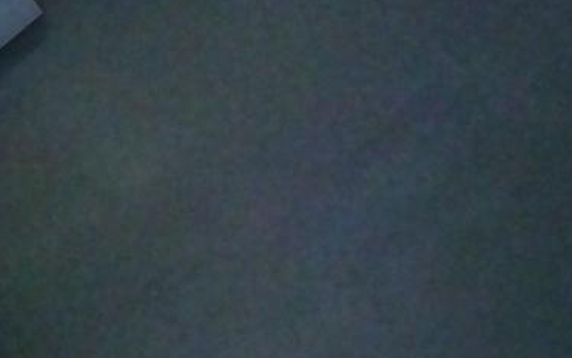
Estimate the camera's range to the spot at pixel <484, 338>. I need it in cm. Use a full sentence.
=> The depth of the spot at pixel <484, 338> is 26.1 centimeters.
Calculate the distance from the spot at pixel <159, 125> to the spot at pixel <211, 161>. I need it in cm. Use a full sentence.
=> The actual distance between the spot at pixel <159, 125> and the spot at pixel <211, 161> is close to 2.8 centimeters.
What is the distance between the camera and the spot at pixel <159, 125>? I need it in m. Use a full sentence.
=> Measured from the camera, the spot at pixel <159, 125> is 0.312 meters away.
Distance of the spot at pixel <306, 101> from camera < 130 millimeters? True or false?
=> false
